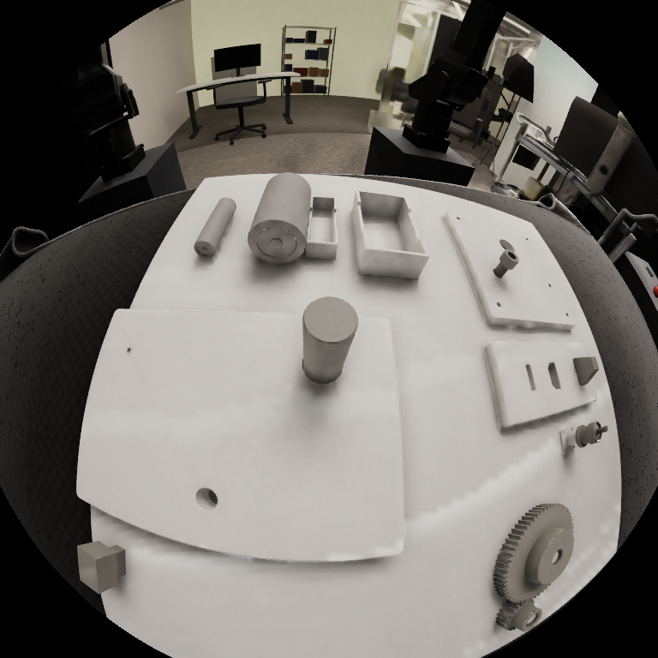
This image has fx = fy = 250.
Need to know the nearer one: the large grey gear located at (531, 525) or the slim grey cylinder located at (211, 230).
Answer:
the large grey gear
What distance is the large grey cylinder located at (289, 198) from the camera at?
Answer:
129 mm
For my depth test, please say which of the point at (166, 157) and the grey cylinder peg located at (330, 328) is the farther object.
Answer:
the point at (166, 157)
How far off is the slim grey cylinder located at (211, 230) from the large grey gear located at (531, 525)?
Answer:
250 mm
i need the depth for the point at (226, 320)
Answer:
109 mm
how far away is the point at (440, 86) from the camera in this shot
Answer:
204 mm
